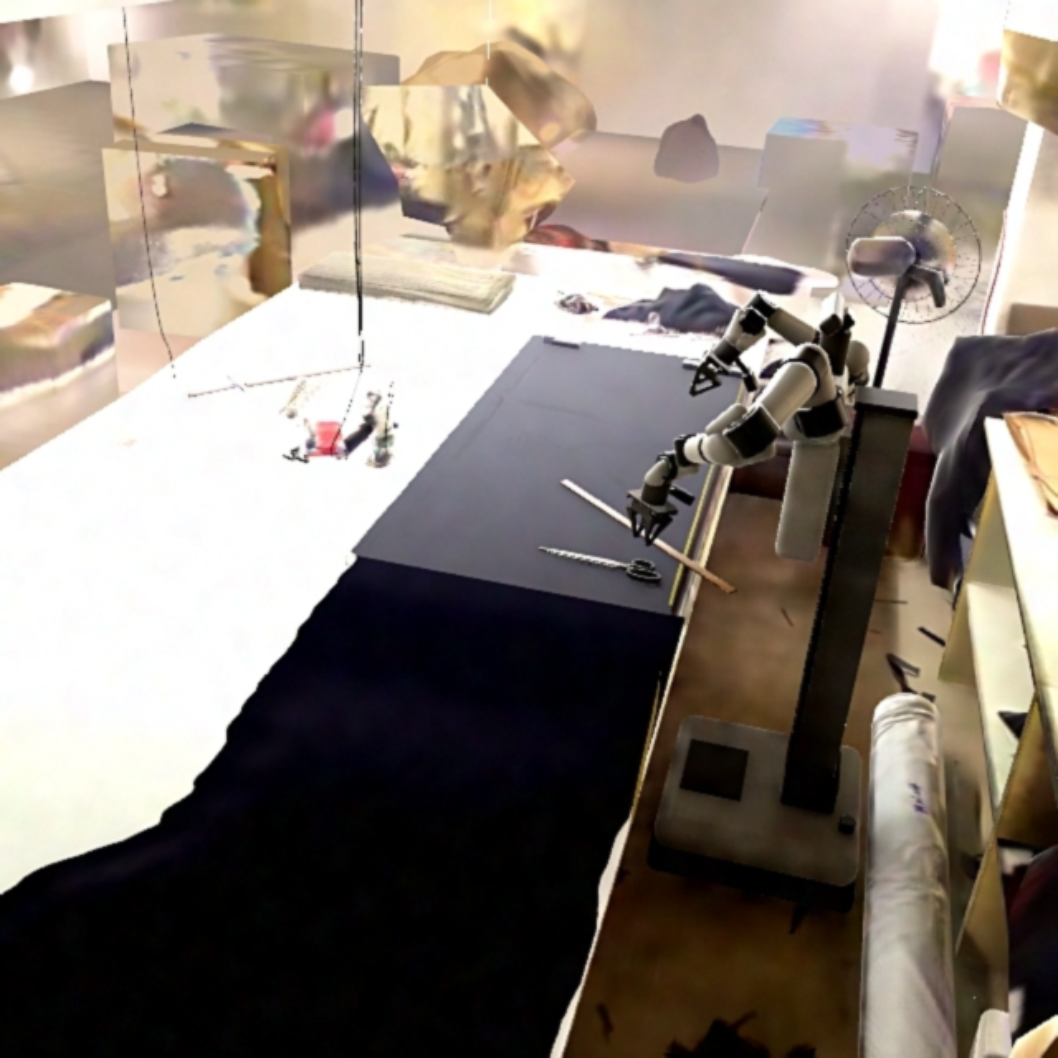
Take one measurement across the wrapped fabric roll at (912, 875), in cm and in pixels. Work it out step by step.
Actual span ≈ 18.4 cm
Endpoints: (866, 875), (948, 875)
Span in the image = 948 − 866 = 82 px
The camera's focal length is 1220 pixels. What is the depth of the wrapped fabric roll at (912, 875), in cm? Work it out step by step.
Depth = focal length × actual span ÷ span in the image = 1220 × 18.4 ÷ 82 = 273.8 cm
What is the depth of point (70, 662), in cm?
233.1
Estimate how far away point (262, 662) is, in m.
2.370
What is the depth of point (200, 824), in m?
1.931
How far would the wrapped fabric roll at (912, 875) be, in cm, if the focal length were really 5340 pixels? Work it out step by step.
Depth = focal length × actual span ÷ span in the image = 5340 × 18.4 ÷ 82 = 1198.2 cm
